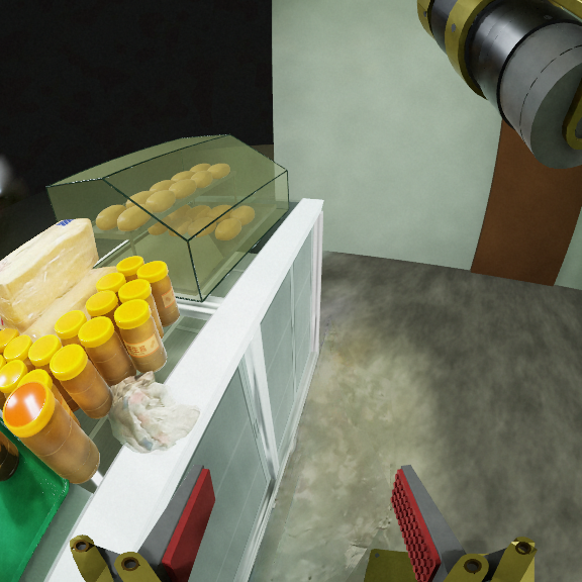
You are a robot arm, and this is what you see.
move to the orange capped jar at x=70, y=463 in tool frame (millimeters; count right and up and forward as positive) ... [-284, -134, 111]
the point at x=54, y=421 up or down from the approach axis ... down
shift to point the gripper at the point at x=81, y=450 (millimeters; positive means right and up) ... [-276, -125]
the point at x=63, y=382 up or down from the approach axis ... down
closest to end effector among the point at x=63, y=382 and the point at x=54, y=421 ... point at x=54, y=421
